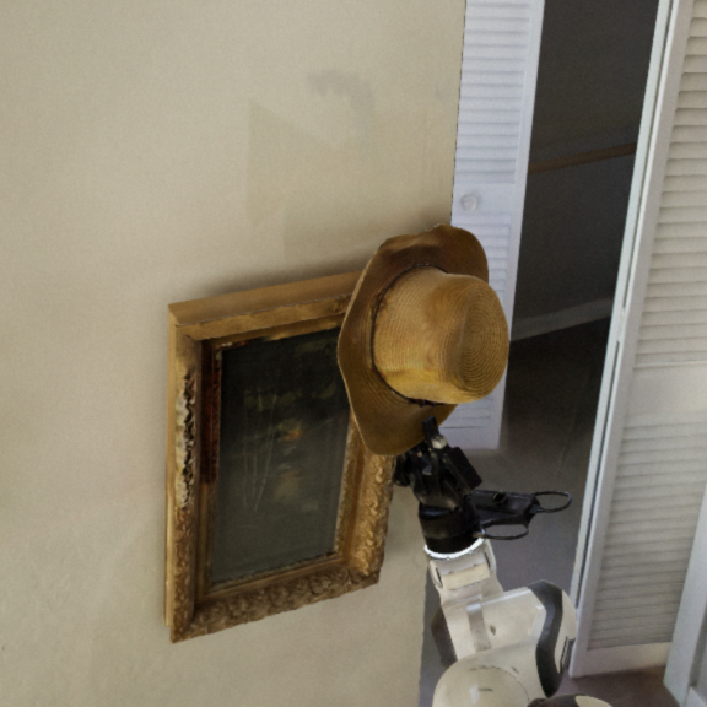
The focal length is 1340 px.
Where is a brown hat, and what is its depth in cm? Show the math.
Pixel: (427, 320)
Edge pixels: (339, 363), (503, 311)
Span in pixels = sqrt((503 - 339)^2 + (363 - 311)^2) = 172 px
Real span ≈ 21.3 cm
Distance from the camera = focal length * real span / span in pixels = 1340 * 21.3 / 172 = 165.9 cm
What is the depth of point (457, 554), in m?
1.762
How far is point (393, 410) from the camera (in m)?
1.657
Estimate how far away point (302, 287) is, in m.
1.572
